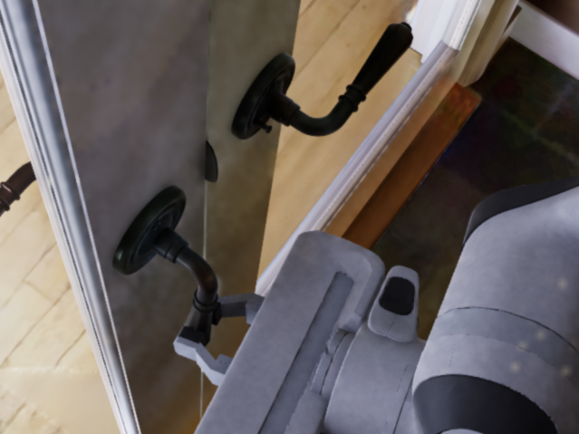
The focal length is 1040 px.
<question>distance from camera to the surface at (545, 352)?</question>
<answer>0.579 m.</answer>
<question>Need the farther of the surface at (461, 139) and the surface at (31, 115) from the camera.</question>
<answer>The surface at (461, 139).</answer>
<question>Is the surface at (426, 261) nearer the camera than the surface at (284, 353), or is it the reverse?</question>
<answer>The surface at (284, 353).</answer>
